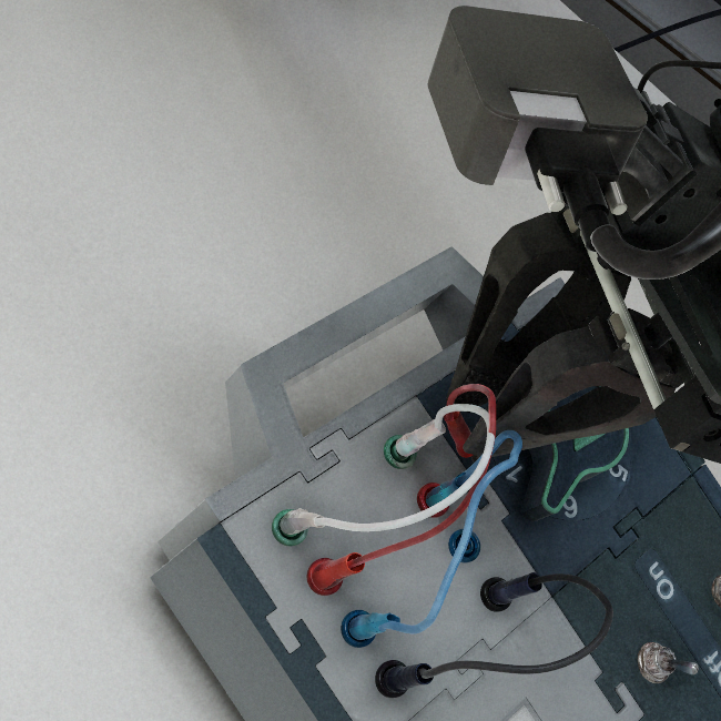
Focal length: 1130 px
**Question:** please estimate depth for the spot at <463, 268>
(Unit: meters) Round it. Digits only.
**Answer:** 0.50

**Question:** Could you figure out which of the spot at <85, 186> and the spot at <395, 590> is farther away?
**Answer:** spot at <85, 186>

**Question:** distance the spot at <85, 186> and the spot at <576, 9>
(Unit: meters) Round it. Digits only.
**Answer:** 0.46

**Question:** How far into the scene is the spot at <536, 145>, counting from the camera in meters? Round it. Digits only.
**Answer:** 0.29

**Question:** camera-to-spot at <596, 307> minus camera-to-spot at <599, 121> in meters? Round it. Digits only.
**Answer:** 0.12

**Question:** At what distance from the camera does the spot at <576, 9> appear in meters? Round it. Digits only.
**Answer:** 0.85

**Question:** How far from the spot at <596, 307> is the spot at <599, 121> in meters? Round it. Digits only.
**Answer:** 0.13

